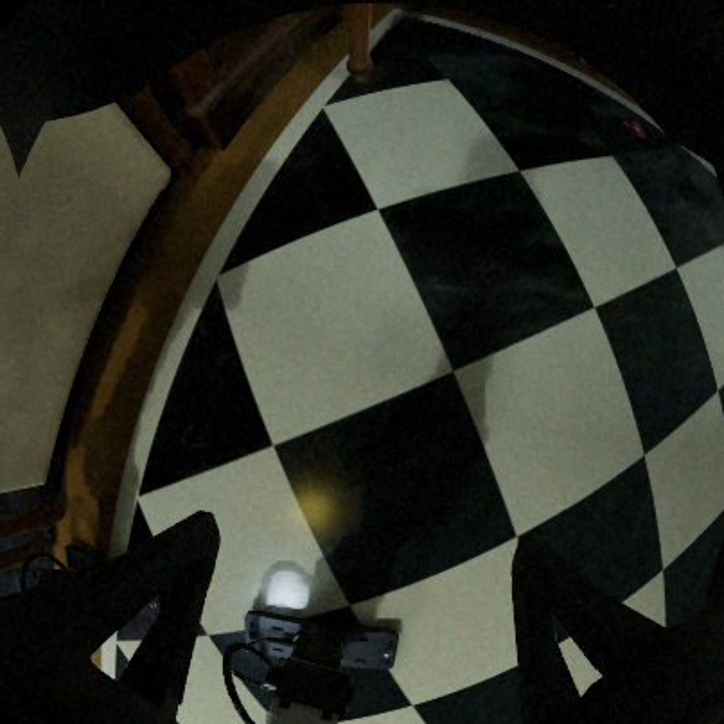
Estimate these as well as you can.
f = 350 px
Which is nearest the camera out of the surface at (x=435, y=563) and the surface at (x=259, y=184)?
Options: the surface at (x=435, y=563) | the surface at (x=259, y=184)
the surface at (x=435, y=563)
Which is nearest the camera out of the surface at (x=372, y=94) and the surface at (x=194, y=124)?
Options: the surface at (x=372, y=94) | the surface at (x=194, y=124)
the surface at (x=194, y=124)
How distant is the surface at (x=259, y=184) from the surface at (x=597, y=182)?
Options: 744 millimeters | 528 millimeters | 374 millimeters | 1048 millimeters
528 millimeters
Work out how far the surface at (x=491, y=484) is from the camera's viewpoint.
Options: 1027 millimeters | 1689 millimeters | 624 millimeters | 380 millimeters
380 millimeters
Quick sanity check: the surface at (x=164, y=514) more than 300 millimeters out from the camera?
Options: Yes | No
Yes
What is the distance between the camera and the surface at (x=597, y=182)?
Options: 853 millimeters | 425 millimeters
425 millimeters
